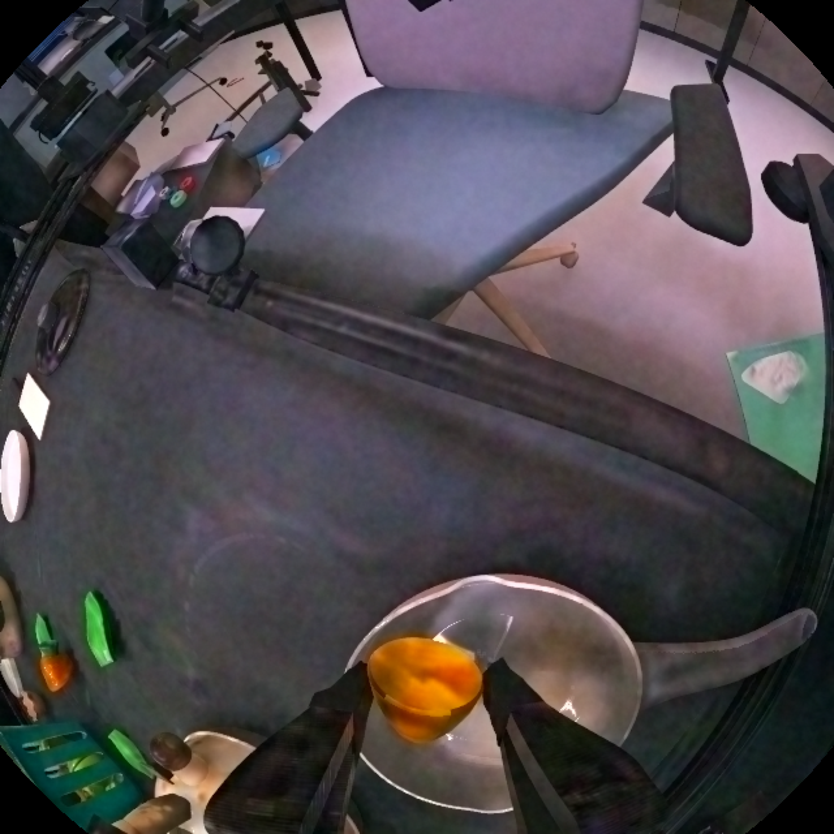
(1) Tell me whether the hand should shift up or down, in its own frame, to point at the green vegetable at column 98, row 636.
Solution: down
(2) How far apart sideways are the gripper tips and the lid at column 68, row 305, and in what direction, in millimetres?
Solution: left 341 millimetres
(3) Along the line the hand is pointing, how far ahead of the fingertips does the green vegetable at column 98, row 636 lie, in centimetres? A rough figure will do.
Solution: approximately 4 centimetres
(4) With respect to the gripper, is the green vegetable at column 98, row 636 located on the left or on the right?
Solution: left
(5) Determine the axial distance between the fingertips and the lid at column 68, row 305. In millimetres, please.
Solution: approximately 165 millimetres
